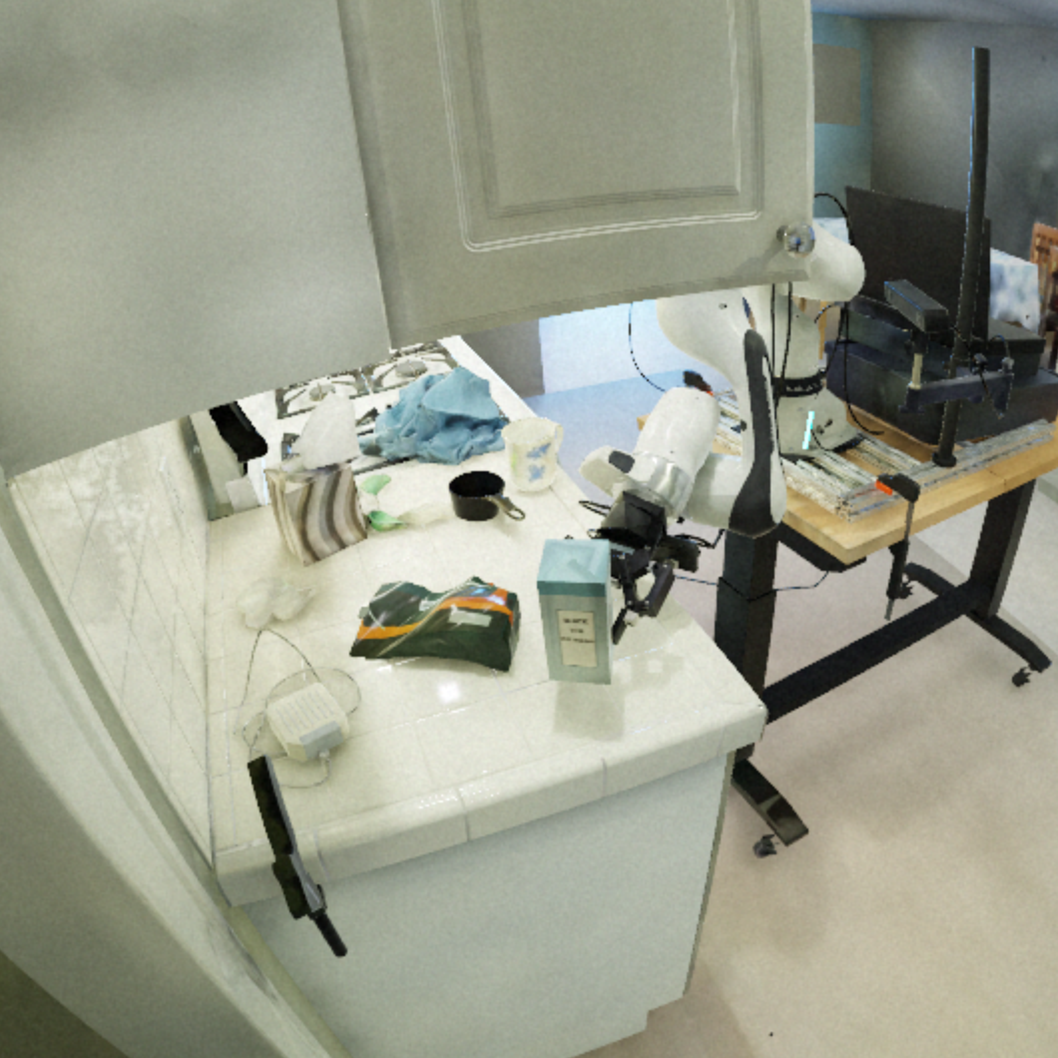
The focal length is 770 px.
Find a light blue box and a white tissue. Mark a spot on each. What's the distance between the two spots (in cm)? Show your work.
Light blue box: at (569, 575), depth ≈ 75.3 cm
White tissue: at (334, 432), depth ≈ 112.2 cm
Offset across the image ≈ 40.8 cm
Depth offset = 112.2 − 75.3 = 36.9 cm
Straight-line distance = √(offset across the image² + depth offset²) = √(40.8² + 36.9²) = 55.0 cm
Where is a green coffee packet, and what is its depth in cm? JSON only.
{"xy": [430, 617], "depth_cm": 93.7}
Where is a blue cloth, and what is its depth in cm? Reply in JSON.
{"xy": [452, 402], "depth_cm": 137.8}
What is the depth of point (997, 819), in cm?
166.1
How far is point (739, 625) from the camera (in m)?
1.541
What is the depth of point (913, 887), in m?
1.566
